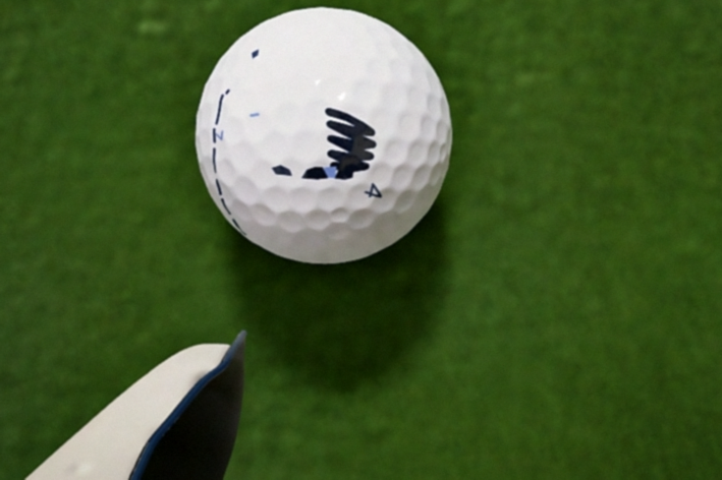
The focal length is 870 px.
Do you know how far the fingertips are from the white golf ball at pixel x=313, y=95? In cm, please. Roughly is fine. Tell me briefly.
Approximately 4 cm.
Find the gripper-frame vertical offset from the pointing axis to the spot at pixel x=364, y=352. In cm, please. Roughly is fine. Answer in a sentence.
The TCP, moving up or down in the gripper frame to center on the spot at pixel x=364, y=352, needs to go 4 cm down.
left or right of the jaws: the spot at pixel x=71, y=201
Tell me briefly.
Left, that's it.
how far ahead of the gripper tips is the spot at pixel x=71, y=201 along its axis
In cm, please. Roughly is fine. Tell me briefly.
7 cm from the fingertips.
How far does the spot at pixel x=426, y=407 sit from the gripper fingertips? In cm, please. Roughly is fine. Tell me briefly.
Estimated at 7 cm.
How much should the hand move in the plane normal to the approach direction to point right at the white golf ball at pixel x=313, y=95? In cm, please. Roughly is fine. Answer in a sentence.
You'd move 1 cm to the left and 2 cm up.
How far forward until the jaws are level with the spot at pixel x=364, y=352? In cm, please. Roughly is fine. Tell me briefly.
5 cm in the pointing direction.
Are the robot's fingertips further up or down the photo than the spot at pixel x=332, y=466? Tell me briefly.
In the photo, the robot's fingertips appear further up.
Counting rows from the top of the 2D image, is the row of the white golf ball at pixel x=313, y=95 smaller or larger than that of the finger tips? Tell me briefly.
The row number is smaller for the white golf ball at pixel x=313, y=95.
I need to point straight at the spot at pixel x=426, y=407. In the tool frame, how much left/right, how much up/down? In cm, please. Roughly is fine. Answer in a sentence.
The in-plane displacement from the gripper axis to the spot at pixel x=426, y=407 amounts to 1 cm to the right and 5 cm down.
